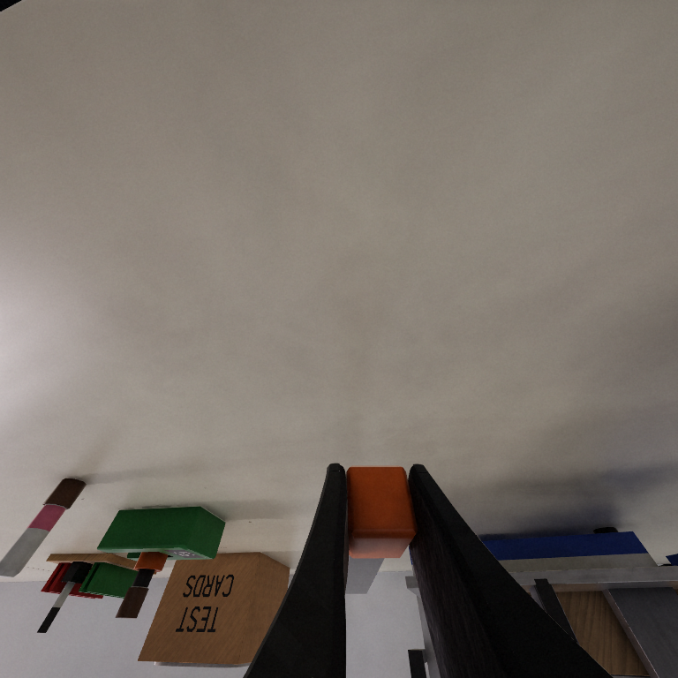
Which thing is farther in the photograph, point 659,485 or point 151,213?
point 659,485

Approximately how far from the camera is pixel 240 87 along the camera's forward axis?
0.058m

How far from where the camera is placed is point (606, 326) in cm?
10.1

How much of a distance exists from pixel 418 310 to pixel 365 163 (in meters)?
0.053

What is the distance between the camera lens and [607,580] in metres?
0.143

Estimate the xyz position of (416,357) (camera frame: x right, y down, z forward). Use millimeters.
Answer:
(35, 8, 113)

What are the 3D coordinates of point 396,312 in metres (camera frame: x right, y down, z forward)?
(0.023, -0.010, 0.098)

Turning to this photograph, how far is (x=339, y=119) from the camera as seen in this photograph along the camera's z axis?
61 millimetres

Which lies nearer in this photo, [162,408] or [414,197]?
[414,197]

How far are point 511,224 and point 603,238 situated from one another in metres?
0.031

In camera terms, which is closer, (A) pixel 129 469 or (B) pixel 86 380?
(B) pixel 86 380

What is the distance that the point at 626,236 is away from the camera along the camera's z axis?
78 millimetres

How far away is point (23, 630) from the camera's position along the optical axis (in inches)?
21.99

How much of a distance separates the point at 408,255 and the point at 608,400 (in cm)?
14.3

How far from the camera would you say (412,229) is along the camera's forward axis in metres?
0.078

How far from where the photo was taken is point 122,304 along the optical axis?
0.096 meters

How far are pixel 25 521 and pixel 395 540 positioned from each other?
0.461 m
